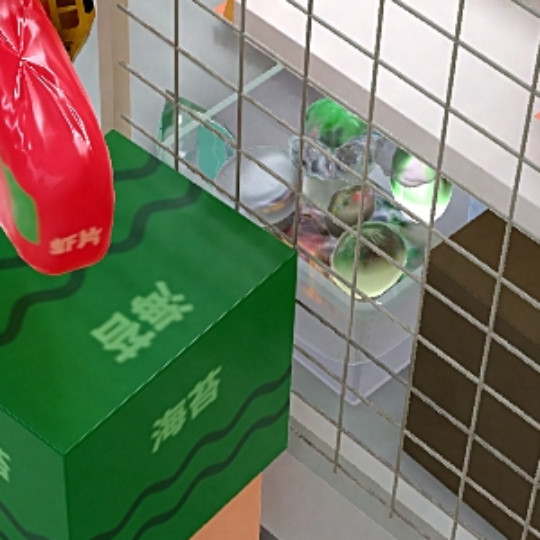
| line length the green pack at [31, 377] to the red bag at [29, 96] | 0.18 m. |
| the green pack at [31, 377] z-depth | 1.27 m. |
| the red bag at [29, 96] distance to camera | 1.19 m. |
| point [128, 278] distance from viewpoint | 1.32 m. |
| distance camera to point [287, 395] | 1.44 m. |
